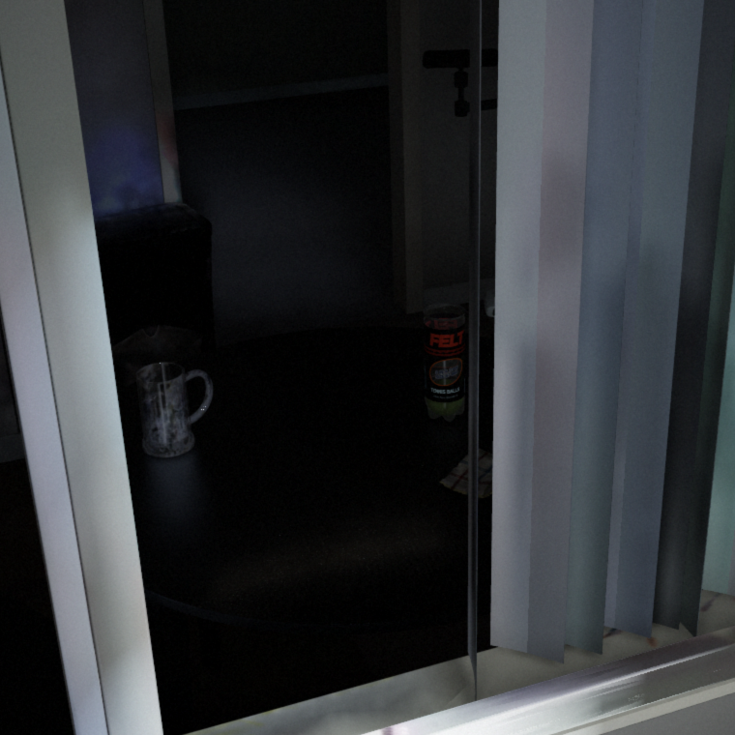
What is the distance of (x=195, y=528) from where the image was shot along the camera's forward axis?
1963 mm

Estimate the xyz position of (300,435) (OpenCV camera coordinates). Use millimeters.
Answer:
(-123, 125, 2234)

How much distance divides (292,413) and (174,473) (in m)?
0.29

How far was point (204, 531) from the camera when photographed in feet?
6.41

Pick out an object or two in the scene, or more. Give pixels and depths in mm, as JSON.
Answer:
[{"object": "clear glass container", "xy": [168, 432], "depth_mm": 2156}, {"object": "clear tube", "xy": [450, 367], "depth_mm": 2205}]

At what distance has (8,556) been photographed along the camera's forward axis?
128.62 inches

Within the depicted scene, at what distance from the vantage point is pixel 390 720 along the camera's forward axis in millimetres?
1348

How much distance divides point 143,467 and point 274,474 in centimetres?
23.6

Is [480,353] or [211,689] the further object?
[211,689]

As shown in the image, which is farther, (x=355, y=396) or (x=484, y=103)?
(x=484, y=103)

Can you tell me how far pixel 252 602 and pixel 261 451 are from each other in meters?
0.45

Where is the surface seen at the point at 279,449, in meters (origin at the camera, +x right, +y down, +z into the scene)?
(-0.159, 0.147, 2.190)

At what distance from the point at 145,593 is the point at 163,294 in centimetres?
217.0

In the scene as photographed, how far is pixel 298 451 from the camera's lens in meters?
2.18

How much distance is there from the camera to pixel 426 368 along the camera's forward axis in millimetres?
2231

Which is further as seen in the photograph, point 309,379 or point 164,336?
point 164,336

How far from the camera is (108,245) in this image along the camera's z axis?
3743 millimetres

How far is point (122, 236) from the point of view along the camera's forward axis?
378.8 cm
